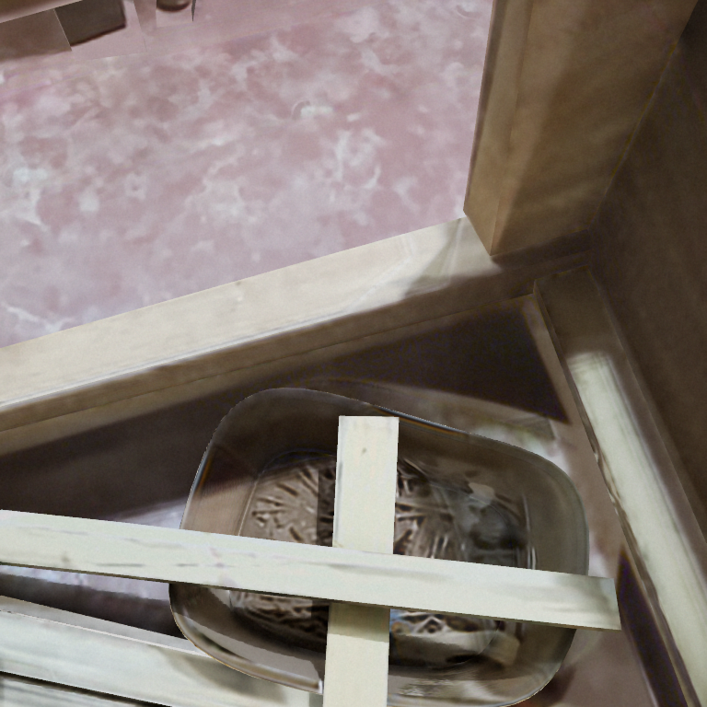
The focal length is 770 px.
closest between the spot at pixel 331,571 and the light wooden slat seen at 363,438 = the spot at pixel 331,571
the spot at pixel 553,666 camera distance = 397 mm
Distance (the light wooden slat seen at 363,438, the spot at pixel 446,620) = 127 mm
less depth (the spot at pixel 682,48 vs the spot at pixel 431,432) = the spot at pixel 682,48
the spot at pixel 331,571 ↔ the spot at pixel 682,48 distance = 273 mm
